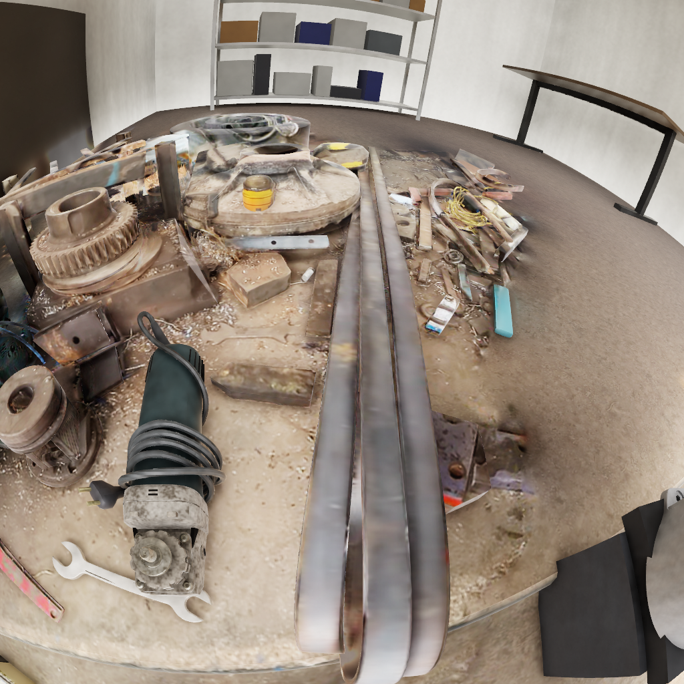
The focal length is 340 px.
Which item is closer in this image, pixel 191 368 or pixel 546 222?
pixel 191 368

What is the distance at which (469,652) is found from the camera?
0.229 metres

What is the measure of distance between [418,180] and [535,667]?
1.249 m

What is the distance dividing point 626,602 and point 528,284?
0.624 meters

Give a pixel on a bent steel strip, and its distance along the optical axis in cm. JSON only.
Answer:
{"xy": [410, 385], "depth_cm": 26.6}

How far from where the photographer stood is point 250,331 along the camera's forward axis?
1.498 feet

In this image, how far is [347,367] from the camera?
1.039ft

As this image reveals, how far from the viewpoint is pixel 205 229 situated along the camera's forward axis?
53.3 cm

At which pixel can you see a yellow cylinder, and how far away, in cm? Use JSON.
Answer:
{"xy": [262, 193], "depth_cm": 49.0}

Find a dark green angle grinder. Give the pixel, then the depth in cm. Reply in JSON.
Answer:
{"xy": [171, 433], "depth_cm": 25.5}

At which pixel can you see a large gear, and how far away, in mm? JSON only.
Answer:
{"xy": [79, 258], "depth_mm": 299}

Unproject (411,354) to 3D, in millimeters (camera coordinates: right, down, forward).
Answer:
(60, 11, 293)

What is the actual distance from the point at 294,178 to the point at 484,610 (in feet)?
2.215

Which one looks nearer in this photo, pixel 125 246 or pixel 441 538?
pixel 441 538

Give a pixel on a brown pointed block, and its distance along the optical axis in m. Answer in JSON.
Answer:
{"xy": [234, 385], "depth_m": 0.371}

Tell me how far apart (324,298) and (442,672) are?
0.513m

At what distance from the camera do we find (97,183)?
388 mm

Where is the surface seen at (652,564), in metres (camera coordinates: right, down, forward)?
(0.250, 0.179, 0.149)

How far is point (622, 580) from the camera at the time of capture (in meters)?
0.169

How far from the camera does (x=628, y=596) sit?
154 mm

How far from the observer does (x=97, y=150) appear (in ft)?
4.136

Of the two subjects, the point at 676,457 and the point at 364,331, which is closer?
the point at 364,331
